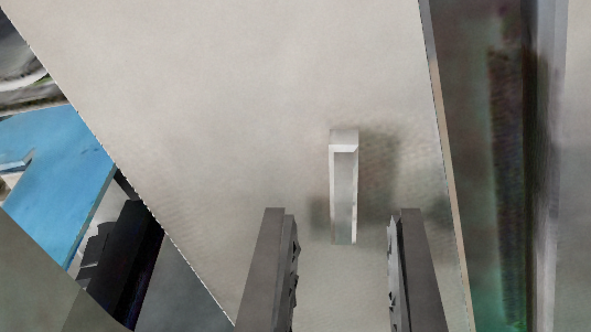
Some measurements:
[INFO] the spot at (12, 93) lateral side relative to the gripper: left
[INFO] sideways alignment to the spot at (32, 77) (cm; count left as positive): +10.4
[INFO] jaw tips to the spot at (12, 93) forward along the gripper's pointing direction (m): 0.078
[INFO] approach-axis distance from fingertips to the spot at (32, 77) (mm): 71
